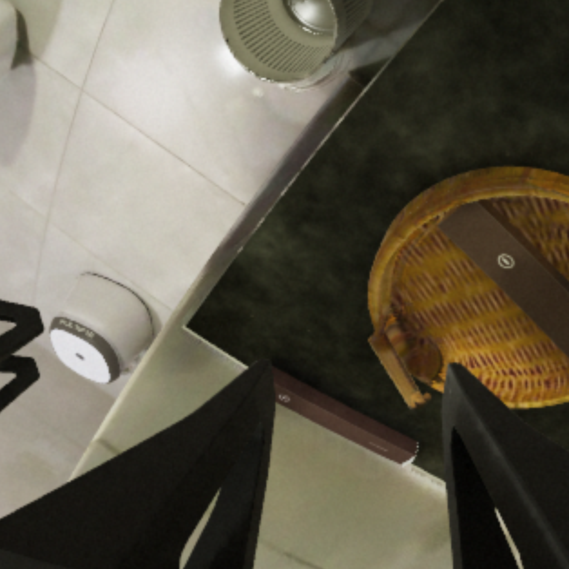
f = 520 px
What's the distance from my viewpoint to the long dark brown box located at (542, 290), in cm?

30.9 cm

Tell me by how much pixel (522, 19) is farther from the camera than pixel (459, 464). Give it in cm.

13.9 cm

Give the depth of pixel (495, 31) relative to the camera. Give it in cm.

24.7 cm

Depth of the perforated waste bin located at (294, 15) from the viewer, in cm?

98.7 cm

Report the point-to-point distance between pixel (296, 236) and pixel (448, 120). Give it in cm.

15.1 cm

